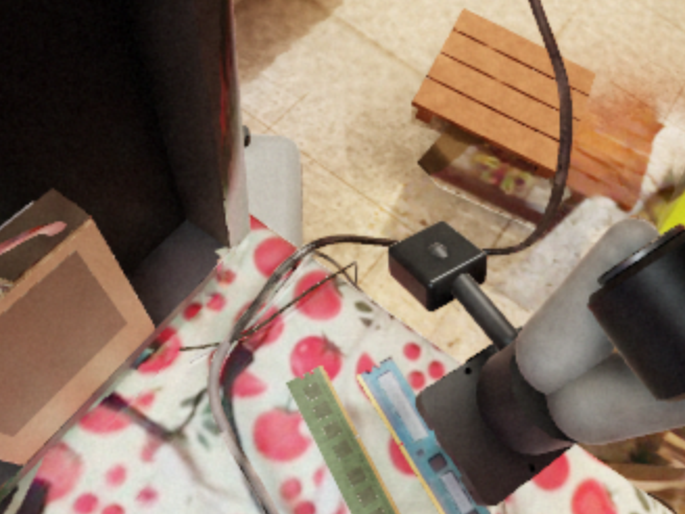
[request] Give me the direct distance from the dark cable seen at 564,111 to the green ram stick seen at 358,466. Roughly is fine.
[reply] 28cm
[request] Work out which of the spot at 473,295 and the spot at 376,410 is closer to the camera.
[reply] The spot at 473,295
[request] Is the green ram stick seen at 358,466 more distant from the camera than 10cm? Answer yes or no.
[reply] Yes
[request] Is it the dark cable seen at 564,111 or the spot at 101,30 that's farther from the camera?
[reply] The dark cable seen at 564,111
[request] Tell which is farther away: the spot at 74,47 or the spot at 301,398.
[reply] The spot at 301,398
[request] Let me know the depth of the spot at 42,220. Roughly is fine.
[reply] 24cm
